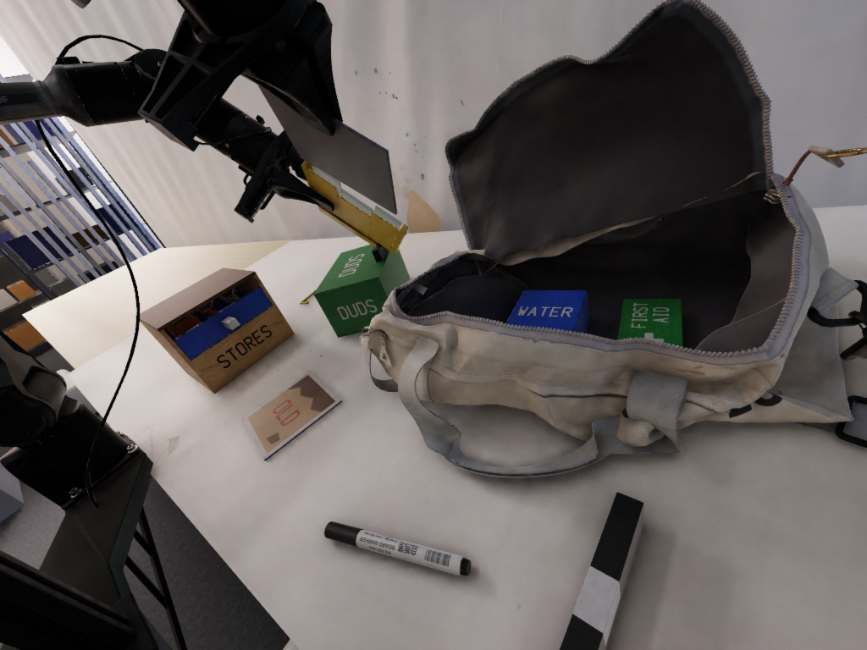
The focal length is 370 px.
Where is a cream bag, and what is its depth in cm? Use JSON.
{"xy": [625, 154], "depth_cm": 39.6}
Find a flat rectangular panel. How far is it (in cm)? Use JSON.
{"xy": [313, 403], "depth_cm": 50.9}
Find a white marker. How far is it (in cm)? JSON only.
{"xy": [444, 562], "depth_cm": 28.0}
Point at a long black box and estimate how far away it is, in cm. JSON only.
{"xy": [594, 596], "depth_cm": 22.2}
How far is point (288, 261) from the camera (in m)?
1.15
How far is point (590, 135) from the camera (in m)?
0.41
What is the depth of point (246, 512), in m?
0.39
